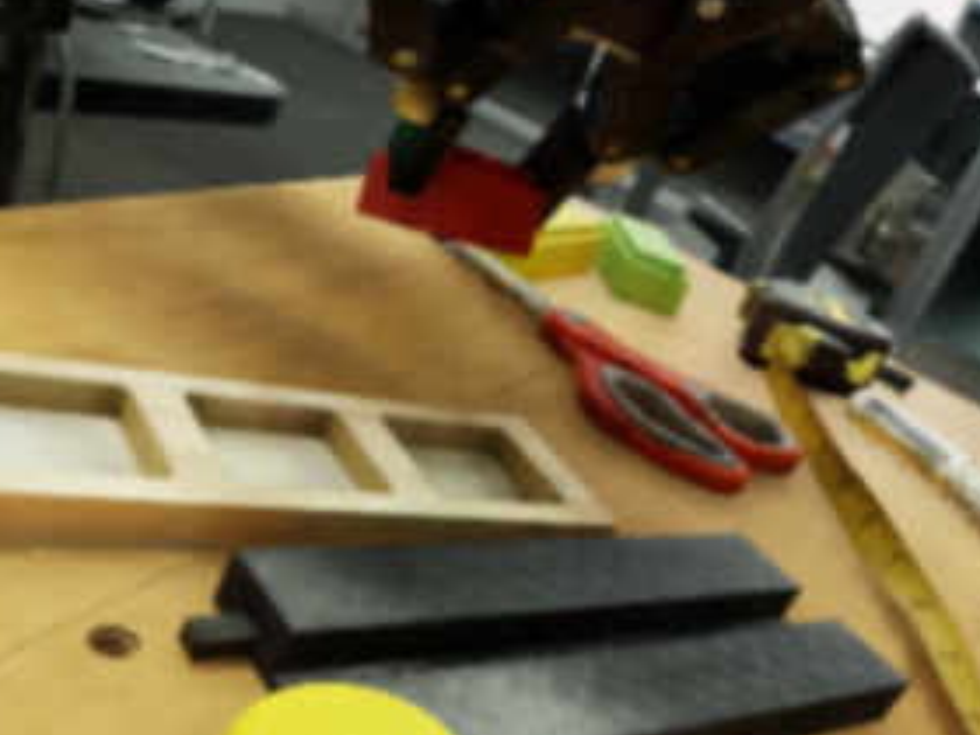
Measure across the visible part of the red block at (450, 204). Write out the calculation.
Physical size ≈ 2.5 cm
Edge pixels: (441, 237), (467, 147)
Size in the image = √((467 - 441)² + (237 - 147)²) = 94 px
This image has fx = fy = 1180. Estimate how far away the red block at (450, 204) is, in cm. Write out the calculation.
Depth = focal length · physical size / size in the image = 1180 · 2.5 / 94 = 31.4 cm
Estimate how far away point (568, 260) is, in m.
0.517
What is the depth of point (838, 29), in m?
0.292
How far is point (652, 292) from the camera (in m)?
0.528
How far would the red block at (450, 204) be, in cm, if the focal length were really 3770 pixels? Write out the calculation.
Depth = focal length · physical size / size in the image = 3770 · 2.5 / 94 = 100.3 cm
